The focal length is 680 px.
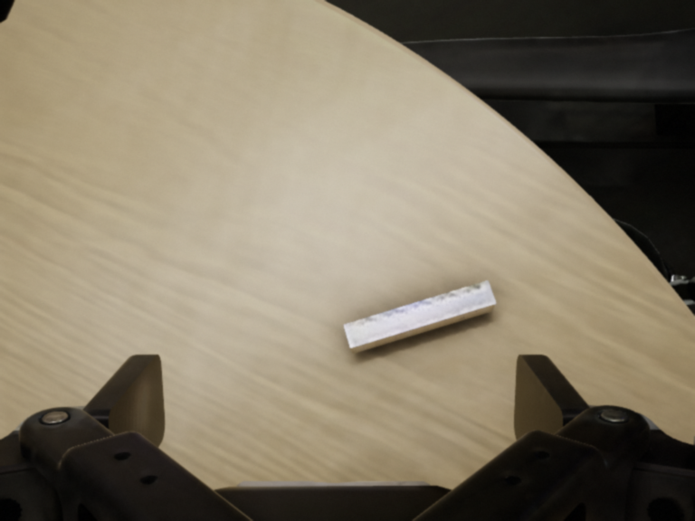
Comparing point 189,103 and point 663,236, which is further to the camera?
point 663,236

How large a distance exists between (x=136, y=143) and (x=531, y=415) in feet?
0.725

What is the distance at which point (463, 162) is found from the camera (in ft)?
0.950

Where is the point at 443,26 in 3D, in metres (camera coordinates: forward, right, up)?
(1.100, 0.156, 0.378)

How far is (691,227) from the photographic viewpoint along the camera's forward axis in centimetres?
100.3

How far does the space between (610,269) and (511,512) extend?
0.211m

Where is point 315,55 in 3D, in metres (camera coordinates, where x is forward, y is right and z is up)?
(0.306, -0.014, 0.092)

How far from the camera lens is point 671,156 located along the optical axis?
1028 mm

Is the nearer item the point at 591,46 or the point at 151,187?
the point at 151,187

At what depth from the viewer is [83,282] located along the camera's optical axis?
291 mm

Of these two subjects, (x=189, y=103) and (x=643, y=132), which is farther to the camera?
(x=643, y=132)

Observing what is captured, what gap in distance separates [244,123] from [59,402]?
14.1 cm

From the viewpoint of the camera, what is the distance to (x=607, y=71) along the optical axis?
38.7 cm

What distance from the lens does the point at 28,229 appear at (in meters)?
0.299

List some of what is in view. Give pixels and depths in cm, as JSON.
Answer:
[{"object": "grey metal block", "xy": [394, 319], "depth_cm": 26.2}]

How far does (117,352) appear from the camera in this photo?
283 millimetres

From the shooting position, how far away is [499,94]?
1.317 ft

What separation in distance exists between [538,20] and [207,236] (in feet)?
3.139
